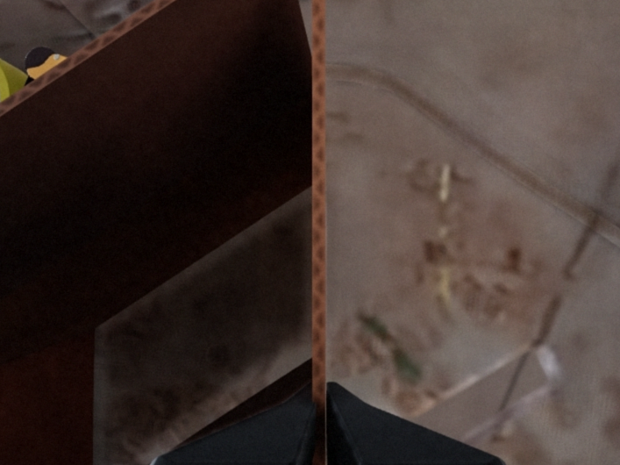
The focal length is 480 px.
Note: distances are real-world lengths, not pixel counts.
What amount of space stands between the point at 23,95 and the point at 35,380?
31.9 cm

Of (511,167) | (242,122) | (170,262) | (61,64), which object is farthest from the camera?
(511,167)

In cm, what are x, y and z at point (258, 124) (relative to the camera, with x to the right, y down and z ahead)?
(-1.9, -3.9, 17.5)

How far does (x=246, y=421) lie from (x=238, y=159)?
134mm

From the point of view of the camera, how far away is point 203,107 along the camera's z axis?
5.68 inches

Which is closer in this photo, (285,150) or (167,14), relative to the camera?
(167,14)

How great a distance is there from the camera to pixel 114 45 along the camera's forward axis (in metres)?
0.103

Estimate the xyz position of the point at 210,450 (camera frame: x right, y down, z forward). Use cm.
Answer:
(-1.4, 3.0, 6.6)

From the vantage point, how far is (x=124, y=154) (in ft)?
0.467

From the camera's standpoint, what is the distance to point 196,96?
137 millimetres

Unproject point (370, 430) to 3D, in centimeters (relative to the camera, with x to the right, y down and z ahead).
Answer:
(1.0, 3.2, 7.8)

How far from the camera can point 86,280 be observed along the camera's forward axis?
239 mm

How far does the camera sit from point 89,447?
1.425 ft

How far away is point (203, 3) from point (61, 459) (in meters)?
0.406

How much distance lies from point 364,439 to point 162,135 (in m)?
0.108

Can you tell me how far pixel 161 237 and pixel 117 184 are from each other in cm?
9.9

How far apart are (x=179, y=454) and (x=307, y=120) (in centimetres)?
16.6

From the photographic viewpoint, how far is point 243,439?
2.83 inches

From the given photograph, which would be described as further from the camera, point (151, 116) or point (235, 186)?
point (235, 186)

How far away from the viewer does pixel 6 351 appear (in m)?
0.285

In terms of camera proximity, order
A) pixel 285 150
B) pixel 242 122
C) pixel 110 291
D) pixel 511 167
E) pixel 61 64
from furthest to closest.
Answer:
pixel 511 167
pixel 110 291
pixel 285 150
pixel 242 122
pixel 61 64

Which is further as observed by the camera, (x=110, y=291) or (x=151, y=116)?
(x=110, y=291)

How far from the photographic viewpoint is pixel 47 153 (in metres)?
0.122
